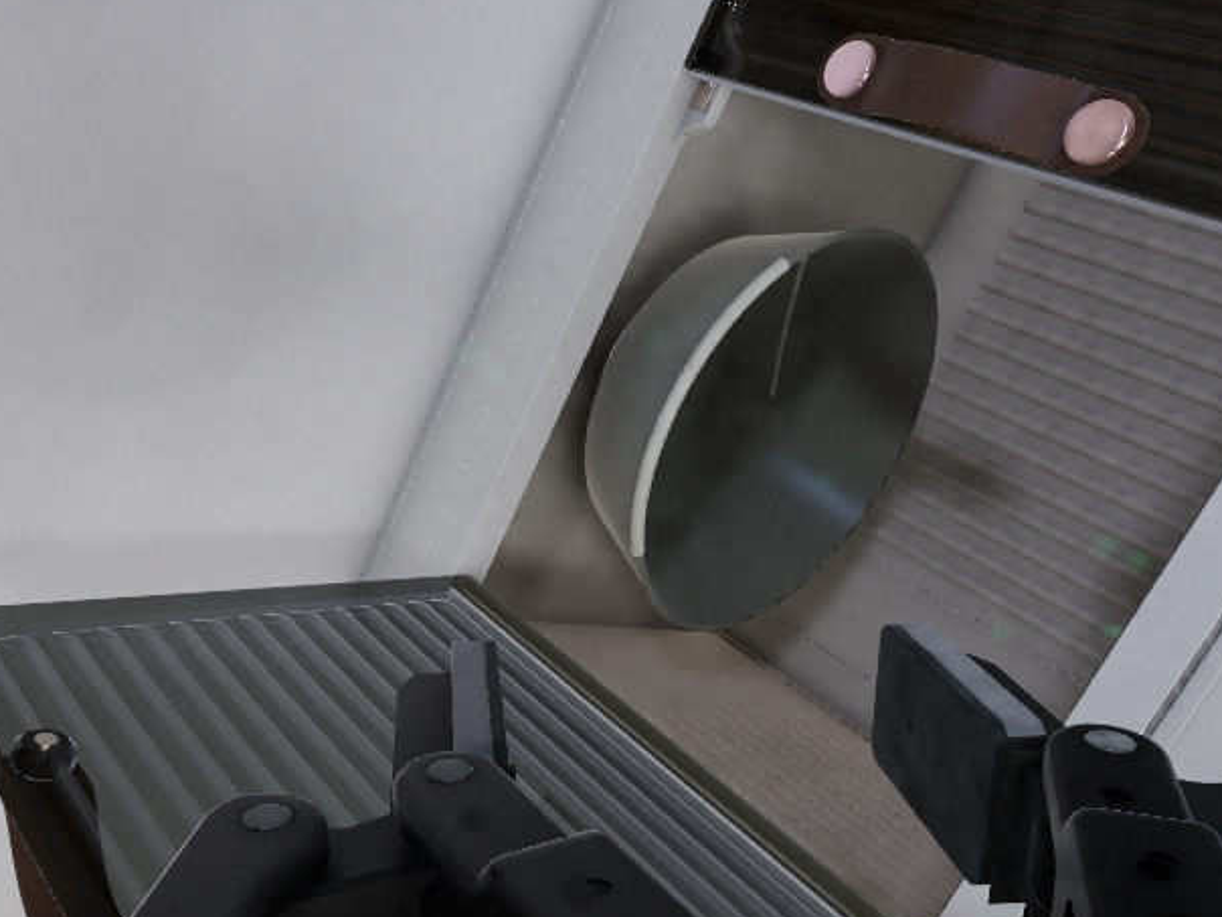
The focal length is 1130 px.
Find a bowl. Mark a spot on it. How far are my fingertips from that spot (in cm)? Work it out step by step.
Where the fingertips would meet: at (683, 687), depth ≈ 16.9 cm
Bowl: at (842, 330), depth ≈ 50.5 cm
Ahead = object depth − fingertip depth = 50.5 − 16.9 = 33.6 cm
Right of the fingertips ≈ 12.9 cm
Down from the fingertips ≈ -12.0 cm
Straight-line distance = √(ahead² + right² + down²) = √(33.6² + 12.9² + (-12.0)²) = 37.9 cm
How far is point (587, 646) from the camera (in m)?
0.534
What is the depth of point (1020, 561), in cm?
54.6
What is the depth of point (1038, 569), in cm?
54.0
